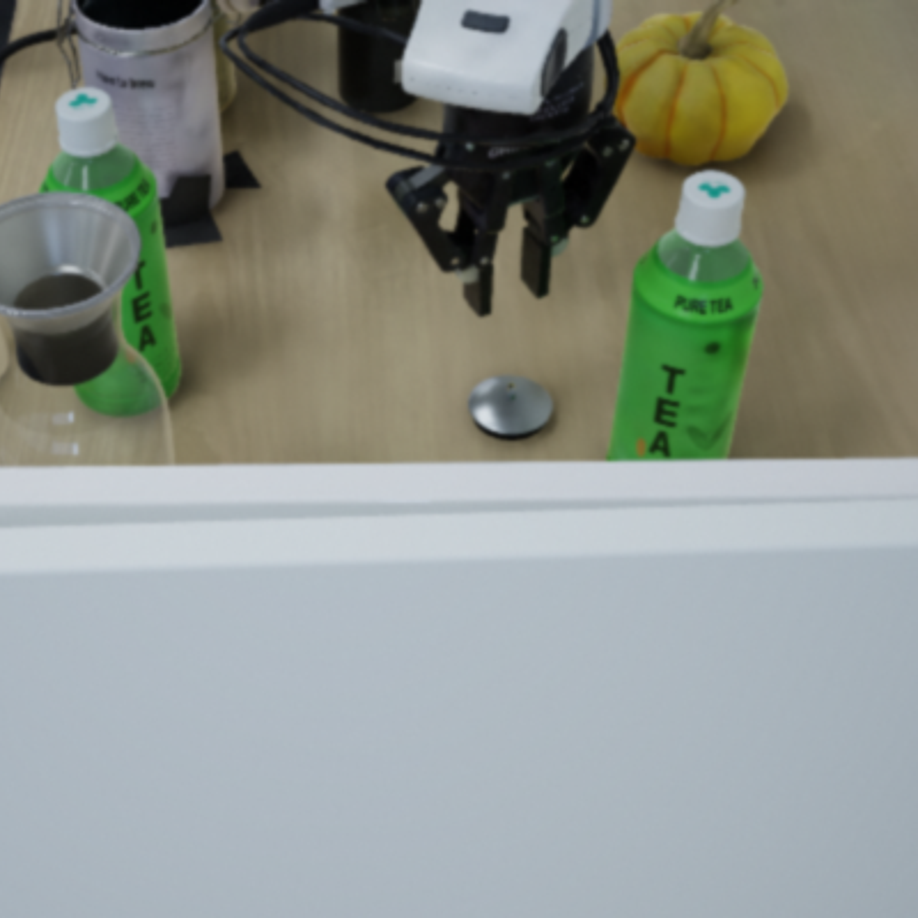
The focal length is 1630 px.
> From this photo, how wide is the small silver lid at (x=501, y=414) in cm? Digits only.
5.1
